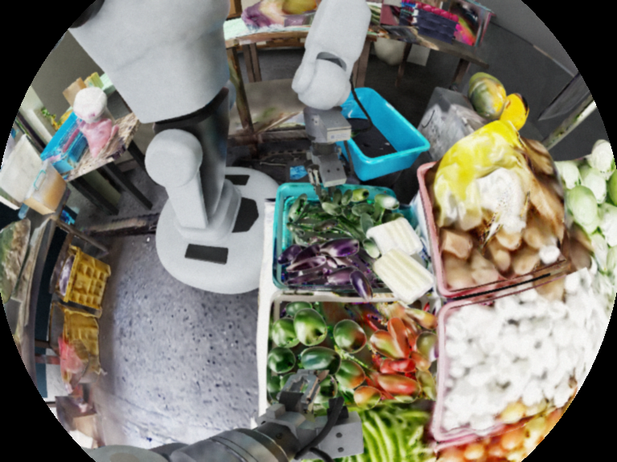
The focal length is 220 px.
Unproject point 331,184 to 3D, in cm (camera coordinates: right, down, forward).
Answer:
(4.6, -9.4, 42.7)

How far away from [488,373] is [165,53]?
29.09 inches

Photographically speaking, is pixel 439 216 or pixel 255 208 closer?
pixel 439 216

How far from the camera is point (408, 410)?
0.975ft

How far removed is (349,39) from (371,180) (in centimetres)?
41.5

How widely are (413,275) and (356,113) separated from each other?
25.41 inches

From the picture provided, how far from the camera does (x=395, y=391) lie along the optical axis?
12.87 inches

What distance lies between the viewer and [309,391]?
193 mm

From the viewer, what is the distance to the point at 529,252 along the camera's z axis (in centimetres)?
28.2

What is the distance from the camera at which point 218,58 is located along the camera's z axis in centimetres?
27.3

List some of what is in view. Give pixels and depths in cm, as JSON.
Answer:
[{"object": "red pepper", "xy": [410, 362], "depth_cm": 35.2}, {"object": "pink plastic bag", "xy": [100, 130], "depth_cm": 59.6}, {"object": "green vegetable", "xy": [305, 324], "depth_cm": 38.4}]

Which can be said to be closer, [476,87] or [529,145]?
[529,145]

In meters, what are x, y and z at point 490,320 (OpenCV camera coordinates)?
(0.352, 0.174, 0.289)

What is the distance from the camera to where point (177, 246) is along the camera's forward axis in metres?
0.73

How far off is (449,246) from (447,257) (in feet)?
0.08

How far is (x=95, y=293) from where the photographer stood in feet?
2.58

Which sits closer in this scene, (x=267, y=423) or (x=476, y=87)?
(x=267, y=423)

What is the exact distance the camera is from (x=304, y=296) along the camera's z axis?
46.8cm
